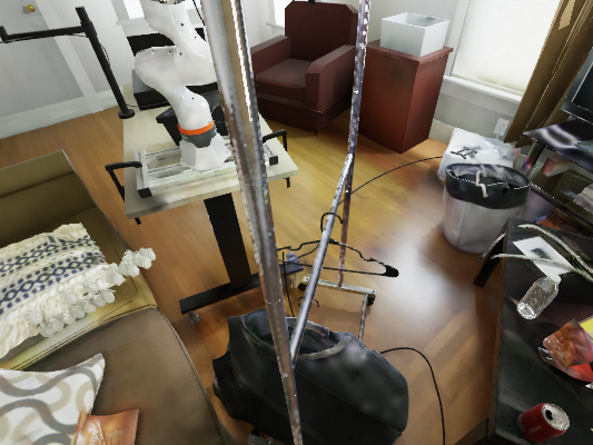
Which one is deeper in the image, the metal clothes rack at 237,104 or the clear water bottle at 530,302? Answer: The clear water bottle is further away.
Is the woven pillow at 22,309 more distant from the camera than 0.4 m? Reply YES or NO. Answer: YES.
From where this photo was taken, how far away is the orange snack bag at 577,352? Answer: The camera is 0.855 m from the orange snack bag at 577,352.
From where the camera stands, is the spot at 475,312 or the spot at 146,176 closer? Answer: Pretty sure it's the spot at 146,176.
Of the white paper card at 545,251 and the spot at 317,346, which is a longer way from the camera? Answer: The white paper card at 545,251 is deeper.
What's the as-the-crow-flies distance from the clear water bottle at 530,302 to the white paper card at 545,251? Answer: Close to 0.359 m.
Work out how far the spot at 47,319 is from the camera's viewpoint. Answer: I'd say 1.001 m.
